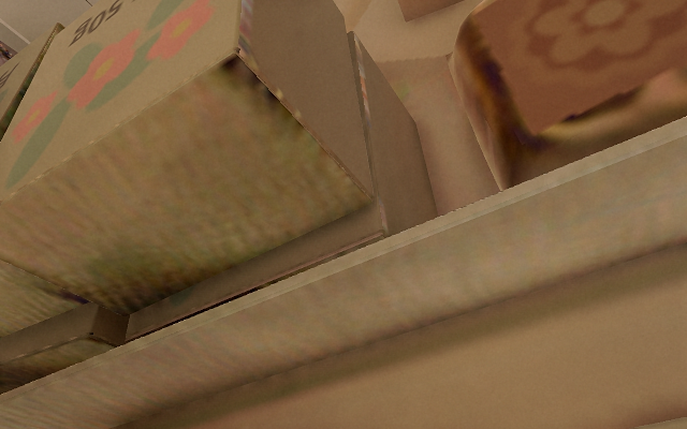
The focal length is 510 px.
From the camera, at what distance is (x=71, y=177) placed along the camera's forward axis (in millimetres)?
108

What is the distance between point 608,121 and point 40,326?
18.9cm

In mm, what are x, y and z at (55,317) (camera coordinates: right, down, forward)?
(-100, 36, 177)

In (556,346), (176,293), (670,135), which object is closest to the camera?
(670,135)

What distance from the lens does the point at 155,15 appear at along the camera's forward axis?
4.94 inches

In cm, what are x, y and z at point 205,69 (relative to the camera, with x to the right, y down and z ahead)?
(-2.5, -2.6, 9.2)

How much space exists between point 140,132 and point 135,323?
7.3 centimetres

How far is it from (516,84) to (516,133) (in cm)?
1.7

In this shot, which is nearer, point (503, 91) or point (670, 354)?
point (670, 354)

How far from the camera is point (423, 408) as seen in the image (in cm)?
11.5

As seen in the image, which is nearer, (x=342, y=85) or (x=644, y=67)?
(x=644, y=67)

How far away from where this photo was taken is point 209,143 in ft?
0.342

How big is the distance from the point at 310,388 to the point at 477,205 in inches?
2.77

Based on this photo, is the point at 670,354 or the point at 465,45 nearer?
the point at 670,354

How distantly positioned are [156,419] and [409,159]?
0.380ft

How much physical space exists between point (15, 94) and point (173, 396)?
0.105 meters

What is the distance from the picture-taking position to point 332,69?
0.452ft

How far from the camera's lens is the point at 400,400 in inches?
4.69

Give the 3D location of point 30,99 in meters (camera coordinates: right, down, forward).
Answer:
(-0.090, -0.033, 0.148)

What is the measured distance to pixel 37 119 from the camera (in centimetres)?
13.3

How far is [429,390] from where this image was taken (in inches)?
4.59

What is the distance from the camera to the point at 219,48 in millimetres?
93

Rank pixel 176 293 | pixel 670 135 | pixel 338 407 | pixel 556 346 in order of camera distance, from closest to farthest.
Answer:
pixel 670 135 < pixel 556 346 < pixel 338 407 < pixel 176 293
